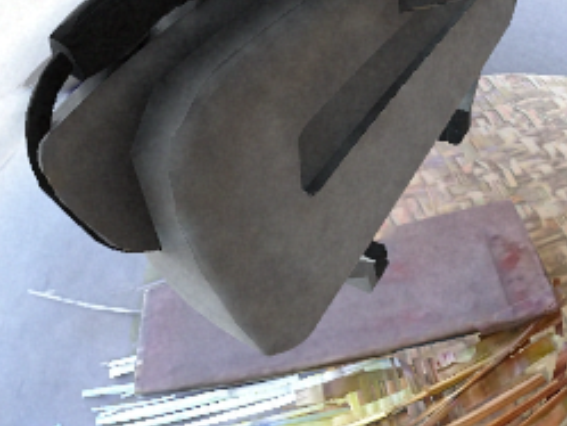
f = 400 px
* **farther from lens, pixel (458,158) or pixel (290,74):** pixel (458,158)
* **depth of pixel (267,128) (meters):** 0.064
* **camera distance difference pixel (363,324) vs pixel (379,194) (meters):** 0.346
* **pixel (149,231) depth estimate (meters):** 0.069
